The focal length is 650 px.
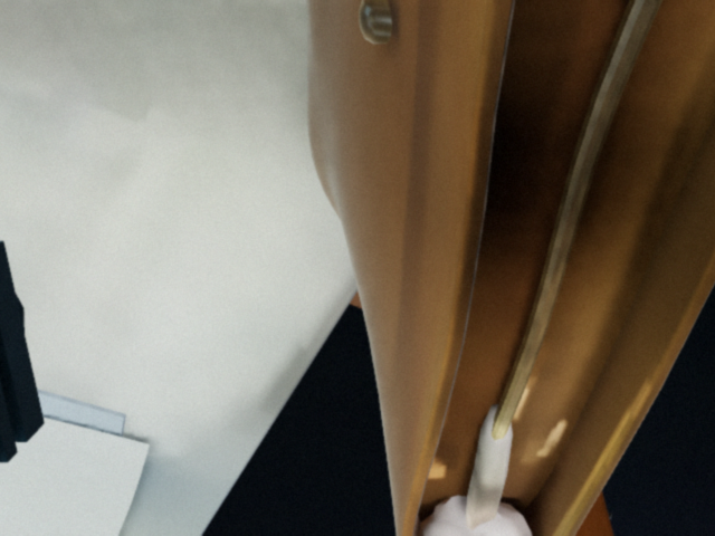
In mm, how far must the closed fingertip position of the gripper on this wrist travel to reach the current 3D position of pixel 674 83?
78

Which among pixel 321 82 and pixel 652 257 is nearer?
pixel 652 257

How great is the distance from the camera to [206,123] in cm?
41.6

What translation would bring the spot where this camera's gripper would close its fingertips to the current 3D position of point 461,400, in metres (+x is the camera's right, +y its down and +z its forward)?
(0.022, 0.026, 0.091)

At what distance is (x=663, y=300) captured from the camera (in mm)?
133

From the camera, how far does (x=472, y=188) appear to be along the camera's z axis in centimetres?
10.4

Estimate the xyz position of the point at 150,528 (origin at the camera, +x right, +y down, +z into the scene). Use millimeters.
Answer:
(-221, 278, 703)

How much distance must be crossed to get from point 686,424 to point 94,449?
1553mm

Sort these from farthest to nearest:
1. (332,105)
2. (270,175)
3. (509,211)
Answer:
(270,175)
(332,105)
(509,211)

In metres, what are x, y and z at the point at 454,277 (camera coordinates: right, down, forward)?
(0.017, 0.002, 0.116)

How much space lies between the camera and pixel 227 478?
0.640 m

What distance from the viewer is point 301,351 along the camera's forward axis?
530 millimetres

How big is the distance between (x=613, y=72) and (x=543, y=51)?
1.3 centimetres

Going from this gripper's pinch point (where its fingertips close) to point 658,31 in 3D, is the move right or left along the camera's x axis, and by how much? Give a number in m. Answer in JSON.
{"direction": "right", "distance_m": 0.046}

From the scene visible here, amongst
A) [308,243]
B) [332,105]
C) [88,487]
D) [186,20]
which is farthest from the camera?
[88,487]

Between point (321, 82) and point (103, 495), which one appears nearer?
point (321, 82)

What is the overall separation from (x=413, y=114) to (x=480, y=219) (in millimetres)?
30

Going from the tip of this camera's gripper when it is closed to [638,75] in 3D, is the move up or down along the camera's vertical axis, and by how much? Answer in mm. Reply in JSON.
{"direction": "up", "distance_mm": 42}

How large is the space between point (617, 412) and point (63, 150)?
0.399m

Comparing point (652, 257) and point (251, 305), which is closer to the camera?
point (652, 257)

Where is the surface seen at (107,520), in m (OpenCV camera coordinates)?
(-0.259, 0.263, 0.685)

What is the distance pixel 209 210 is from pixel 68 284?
13.8 cm

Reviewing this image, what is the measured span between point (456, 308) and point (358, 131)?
0.069 m

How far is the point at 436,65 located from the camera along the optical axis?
11.1cm

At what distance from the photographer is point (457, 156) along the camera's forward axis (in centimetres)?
10.7

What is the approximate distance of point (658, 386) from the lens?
13.3 cm

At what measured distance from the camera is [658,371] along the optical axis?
0.131 meters
